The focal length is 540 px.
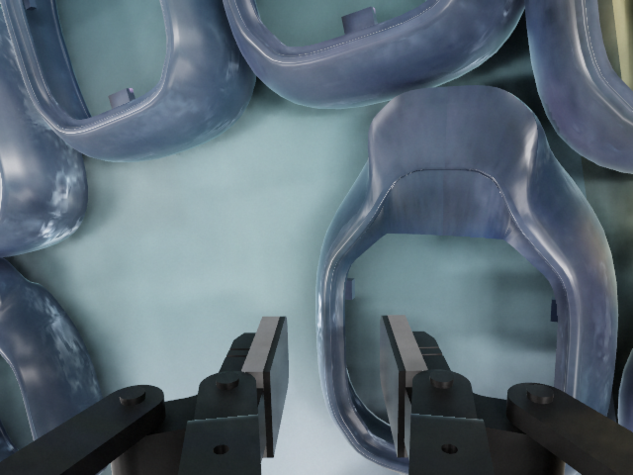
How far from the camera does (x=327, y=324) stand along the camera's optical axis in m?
0.161

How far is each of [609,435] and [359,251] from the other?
7.9 cm

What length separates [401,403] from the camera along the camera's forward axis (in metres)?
0.121

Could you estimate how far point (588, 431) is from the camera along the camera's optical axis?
0.309 feet

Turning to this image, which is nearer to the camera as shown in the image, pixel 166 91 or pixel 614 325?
pixel 614 325

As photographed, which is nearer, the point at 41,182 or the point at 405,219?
the point at 405,219

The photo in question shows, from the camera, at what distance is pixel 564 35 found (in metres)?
0.118

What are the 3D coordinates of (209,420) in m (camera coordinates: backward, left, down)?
(-0.092, 0.018, 0.031)

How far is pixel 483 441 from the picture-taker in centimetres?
8.4

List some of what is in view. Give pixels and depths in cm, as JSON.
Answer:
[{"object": "dark navy housing", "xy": [489, 181], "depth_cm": 13.7}]

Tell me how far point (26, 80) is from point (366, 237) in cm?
13.3

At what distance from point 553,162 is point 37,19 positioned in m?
0.194

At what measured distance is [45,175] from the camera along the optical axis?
8.35 inches

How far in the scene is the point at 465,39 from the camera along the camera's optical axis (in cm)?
13.4

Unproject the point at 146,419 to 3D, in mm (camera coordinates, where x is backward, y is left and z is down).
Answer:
(-103, 33, 35)

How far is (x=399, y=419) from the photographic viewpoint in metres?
0.122

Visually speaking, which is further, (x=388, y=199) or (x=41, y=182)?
(x=41, y=182)

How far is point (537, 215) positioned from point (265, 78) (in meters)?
0.085
